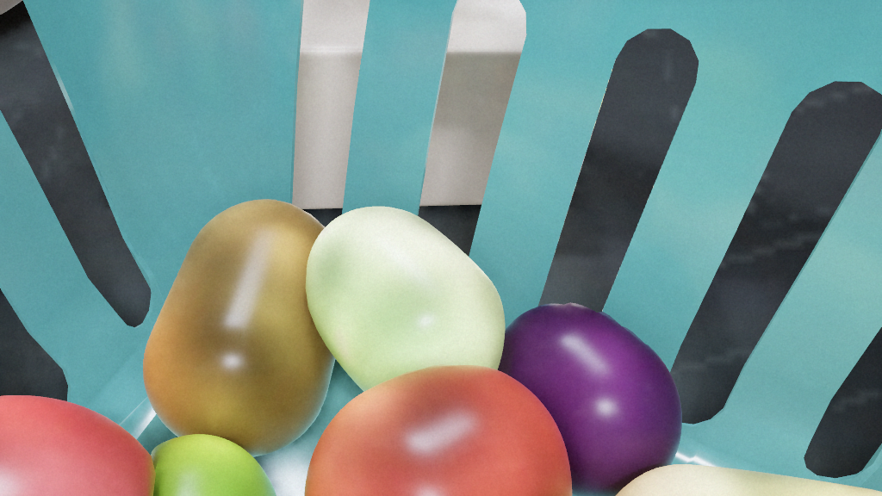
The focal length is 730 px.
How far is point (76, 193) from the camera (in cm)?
21.1
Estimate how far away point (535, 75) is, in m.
0.14
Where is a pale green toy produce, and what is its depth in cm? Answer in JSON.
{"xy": [385, 318], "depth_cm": 13.1}
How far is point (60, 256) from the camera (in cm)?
14.8
